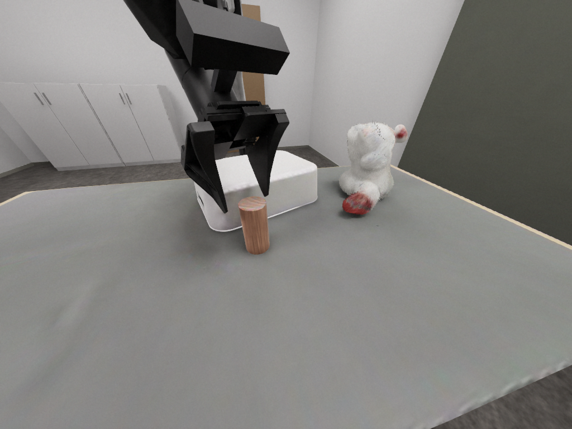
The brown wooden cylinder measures 4.2 cm across.
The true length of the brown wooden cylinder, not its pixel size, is 10.4 cm.
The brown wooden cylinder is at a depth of 27.3 cm.
